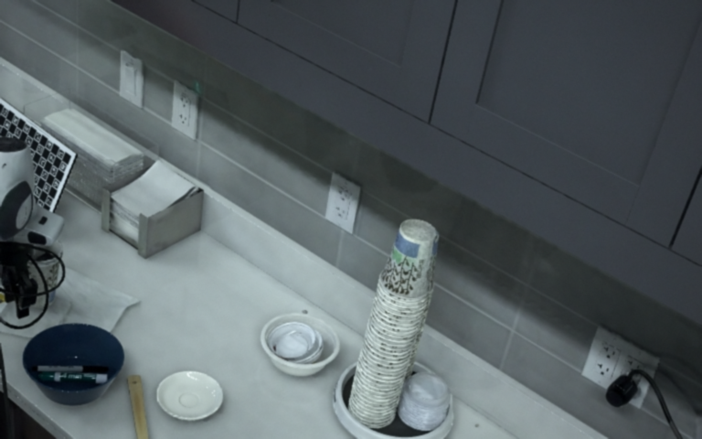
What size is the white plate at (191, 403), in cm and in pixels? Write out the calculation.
Actual size ~ 12.0 cm
Edges: (156, 396), (222, 396)
Size in pixels = 222 - 156 = 66 px
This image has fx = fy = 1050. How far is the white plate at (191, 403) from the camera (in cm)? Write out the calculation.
Depth = focal length * actual size / size in pixels = 1050 * 12.0 / 66 = 190.9 cm
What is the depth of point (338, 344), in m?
2.041
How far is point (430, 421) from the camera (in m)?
1.928
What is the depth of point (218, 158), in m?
2.261
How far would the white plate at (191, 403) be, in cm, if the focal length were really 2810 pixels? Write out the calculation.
Depth = focal length * actual size / size in pixels = 2810 * 12.0 / 66 = 510.9 cm
